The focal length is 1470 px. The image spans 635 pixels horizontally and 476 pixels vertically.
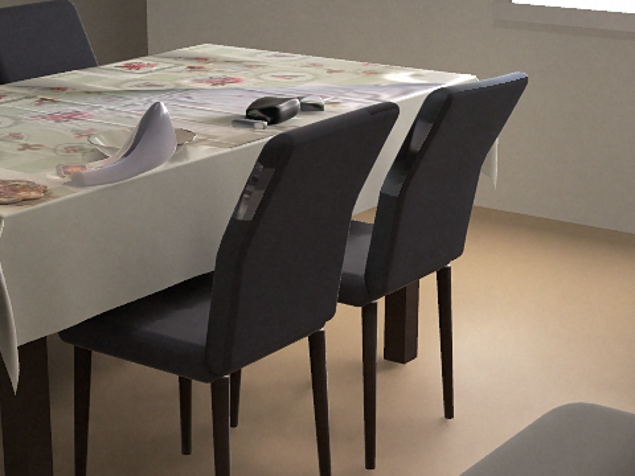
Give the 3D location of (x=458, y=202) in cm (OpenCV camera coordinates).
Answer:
(34.0, -8.5, 354.6)

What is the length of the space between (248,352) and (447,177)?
29.84 inches

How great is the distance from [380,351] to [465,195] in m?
0.838

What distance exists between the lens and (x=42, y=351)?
292.6cm

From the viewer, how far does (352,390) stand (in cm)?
396.9

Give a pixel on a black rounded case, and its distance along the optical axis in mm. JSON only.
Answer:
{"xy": [271, 111], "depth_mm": 3363}

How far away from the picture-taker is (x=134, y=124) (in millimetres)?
3390

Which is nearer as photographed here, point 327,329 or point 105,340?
point 105,340

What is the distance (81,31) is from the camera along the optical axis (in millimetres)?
4500

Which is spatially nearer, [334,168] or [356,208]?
[334,168]

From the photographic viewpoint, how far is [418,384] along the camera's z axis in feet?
13.182

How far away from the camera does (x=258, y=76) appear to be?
13.129 ft

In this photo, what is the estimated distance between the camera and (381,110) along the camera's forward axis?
115.48 inches

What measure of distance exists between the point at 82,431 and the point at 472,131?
1.114 metres

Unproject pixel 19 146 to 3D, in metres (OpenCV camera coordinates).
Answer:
(-0.649, -0.200, 3.177)

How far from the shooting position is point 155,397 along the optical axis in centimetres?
391.3

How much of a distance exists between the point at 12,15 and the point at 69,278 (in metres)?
1.723

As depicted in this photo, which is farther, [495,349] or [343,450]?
[495,349]
